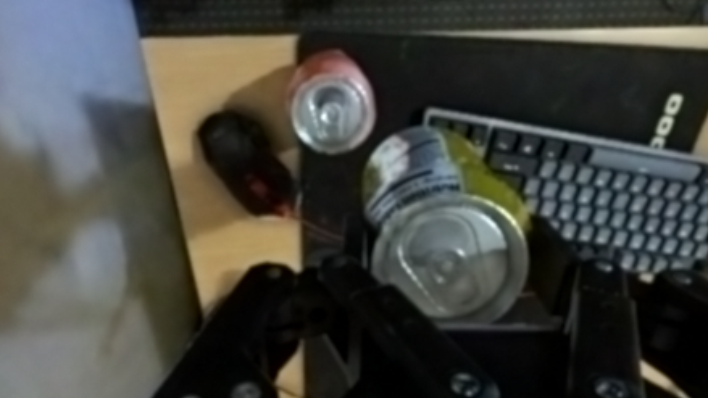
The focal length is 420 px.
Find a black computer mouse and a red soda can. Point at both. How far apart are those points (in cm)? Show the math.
Black computer mouse: pixel (250, 153), depth ≈ 40.0 cm
Red soda can: pixel (324, 99), depth ≈ 30.4 cm
Difference in the image plane ≈ 7.9 cm
Depth difference = 40.0 − 30.4 = 9.6 cm
Distance = √(difference in the image plane² + depth difference²) = √(7.9² + 9.6²) = 12.4 cm
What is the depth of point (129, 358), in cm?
96.5
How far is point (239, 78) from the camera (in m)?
0.401
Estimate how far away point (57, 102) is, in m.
0.747
